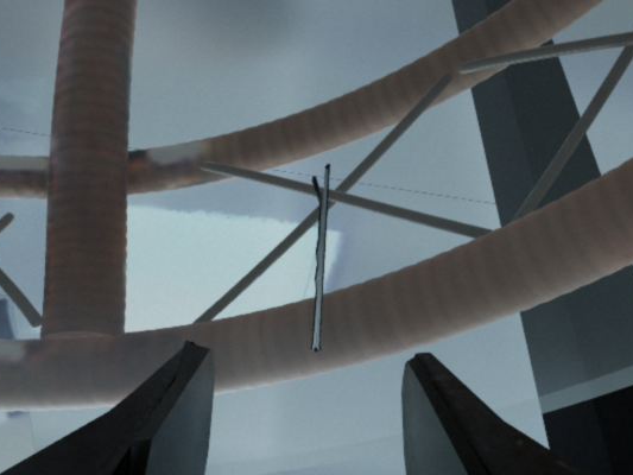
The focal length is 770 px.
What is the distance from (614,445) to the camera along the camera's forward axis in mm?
305

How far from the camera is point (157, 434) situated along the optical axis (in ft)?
0.309

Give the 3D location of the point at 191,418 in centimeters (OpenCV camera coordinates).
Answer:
(-2.0, 2.9, 12.2)

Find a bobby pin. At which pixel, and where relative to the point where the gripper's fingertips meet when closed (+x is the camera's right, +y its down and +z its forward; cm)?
(318, 255), offset (0.2, -1.6, 1.0)

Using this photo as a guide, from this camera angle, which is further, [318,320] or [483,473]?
[318,320]

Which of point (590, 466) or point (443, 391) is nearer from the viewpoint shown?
point (443, 391)

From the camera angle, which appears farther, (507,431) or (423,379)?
(423,379)

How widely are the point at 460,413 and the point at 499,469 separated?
0.064 feet

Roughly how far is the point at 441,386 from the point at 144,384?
0.152ft

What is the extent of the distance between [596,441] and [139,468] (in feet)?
0.862

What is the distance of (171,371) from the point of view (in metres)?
0.125

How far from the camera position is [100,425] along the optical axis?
0.329 feet

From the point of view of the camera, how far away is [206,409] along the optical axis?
140mm

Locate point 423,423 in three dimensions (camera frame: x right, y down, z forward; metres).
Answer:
(0.017, 0.029, 0.121)

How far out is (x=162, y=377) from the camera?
12.2cm

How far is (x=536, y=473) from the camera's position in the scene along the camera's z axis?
0.088 meters

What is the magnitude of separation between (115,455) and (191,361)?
0.039 metres

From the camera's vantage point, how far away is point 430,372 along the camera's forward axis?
13.0 centimetres
